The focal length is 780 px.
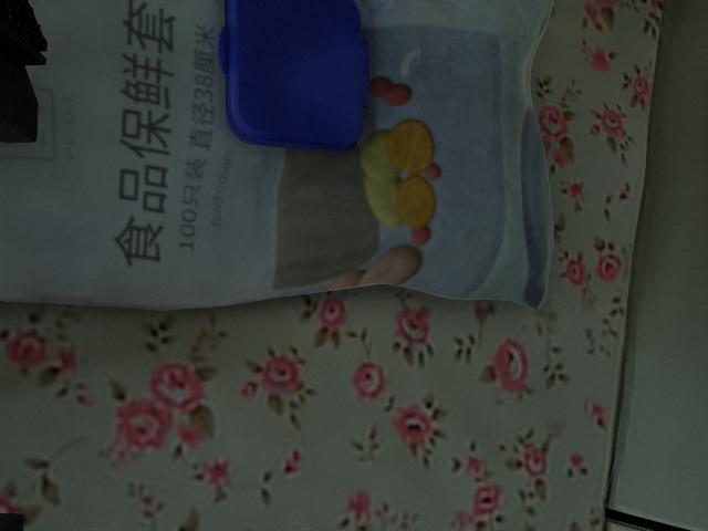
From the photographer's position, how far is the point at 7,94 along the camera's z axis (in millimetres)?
160

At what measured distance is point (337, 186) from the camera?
0.33 meters

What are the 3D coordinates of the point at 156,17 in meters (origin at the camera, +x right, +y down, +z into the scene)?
(-0.075, -0.094, 0.297)

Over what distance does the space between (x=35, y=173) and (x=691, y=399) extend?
13.71 inches

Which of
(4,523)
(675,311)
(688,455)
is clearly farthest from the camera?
(675,311)

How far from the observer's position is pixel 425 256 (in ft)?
1.13

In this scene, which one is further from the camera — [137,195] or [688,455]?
[688,455]

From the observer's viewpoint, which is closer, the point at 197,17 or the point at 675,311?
the point at 197,17

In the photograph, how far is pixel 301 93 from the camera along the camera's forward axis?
324 millimetres

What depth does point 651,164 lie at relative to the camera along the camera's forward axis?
0.49 metres

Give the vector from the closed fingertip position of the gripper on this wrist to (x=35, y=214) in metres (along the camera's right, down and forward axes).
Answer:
(-0.043, -0.034, 0.091)

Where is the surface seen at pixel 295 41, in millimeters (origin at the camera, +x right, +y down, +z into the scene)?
(-24, -93, 324)

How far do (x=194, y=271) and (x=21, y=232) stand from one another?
6.7 centimetres

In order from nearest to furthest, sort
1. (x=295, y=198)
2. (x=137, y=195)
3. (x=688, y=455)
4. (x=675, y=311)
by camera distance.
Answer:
(x=137, y=195) → (x=295, y=198) → (x=688, y=455) → (x=675, y=311)

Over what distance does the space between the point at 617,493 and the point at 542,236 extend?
175 millimetres

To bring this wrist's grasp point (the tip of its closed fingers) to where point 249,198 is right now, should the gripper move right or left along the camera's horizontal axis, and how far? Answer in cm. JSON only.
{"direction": "right", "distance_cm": 3.0}

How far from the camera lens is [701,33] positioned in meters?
0.48

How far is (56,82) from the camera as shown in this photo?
28.3cm

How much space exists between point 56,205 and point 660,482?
1.124 ft

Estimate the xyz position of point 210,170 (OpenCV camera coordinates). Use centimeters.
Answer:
(-5.7, -3.8, 31.3)

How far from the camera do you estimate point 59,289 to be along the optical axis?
0.965 feet

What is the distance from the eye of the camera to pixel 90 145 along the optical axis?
292 mm

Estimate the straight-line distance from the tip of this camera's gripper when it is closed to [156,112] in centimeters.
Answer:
12.7

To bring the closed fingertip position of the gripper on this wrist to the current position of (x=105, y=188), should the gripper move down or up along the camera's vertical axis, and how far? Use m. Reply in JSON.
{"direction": "up", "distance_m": 0.044}

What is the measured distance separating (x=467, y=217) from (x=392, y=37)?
0.285ft

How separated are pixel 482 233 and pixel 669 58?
239mm

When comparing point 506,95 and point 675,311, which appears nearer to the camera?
point 506,95
